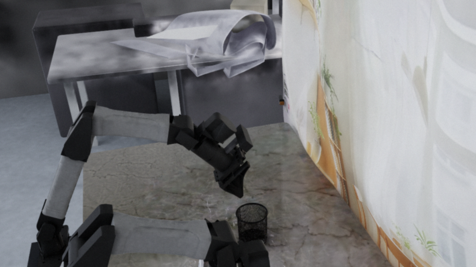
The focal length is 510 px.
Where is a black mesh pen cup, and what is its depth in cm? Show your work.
Location: (262, 236)
Edge pixels: (237, 222), (267, 223)
Span in the image = √((267 - 237)² + (223 - 222)²) = 30 px
Physical span ≈ 8.2 cm
Depth = focal length · physical span / span in the image = 510 · 8.2 / 30 = 139.4 cm
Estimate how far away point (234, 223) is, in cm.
153.1
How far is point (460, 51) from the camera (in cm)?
72.3
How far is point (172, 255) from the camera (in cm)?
141.6
